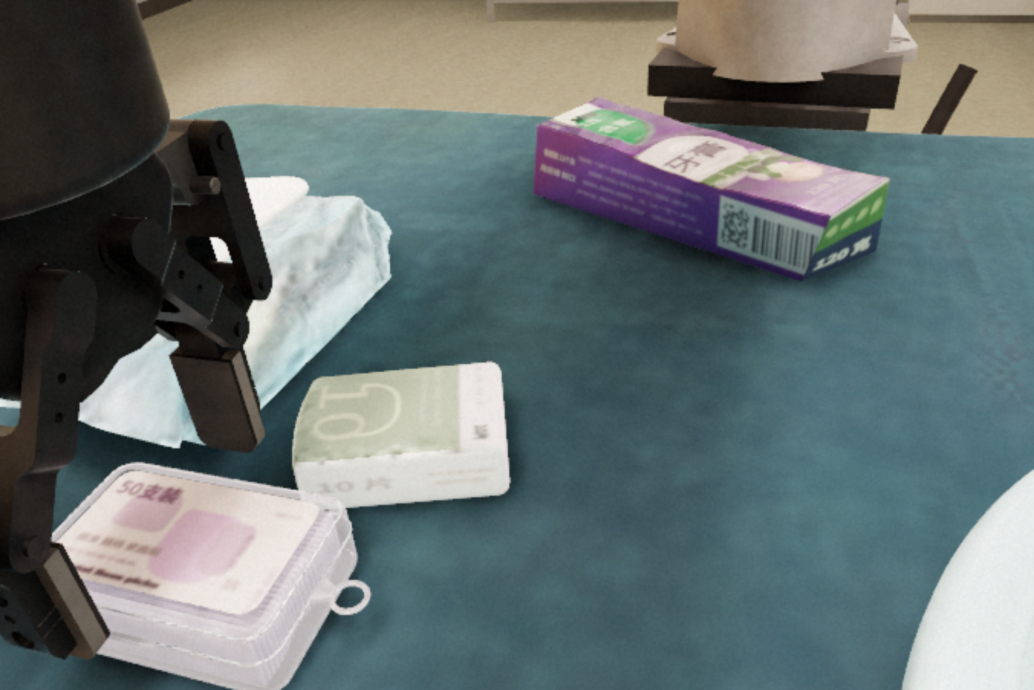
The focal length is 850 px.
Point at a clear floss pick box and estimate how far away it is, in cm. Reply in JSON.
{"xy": [144, 545], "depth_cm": 25.3}
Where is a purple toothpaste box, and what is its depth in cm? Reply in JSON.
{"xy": [782, 221], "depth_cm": 38.7}
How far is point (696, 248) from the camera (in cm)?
43.3
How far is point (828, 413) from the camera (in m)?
0.319
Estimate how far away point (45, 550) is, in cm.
19.8
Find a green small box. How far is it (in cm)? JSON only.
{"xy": [375, 445], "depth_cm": 28.4}
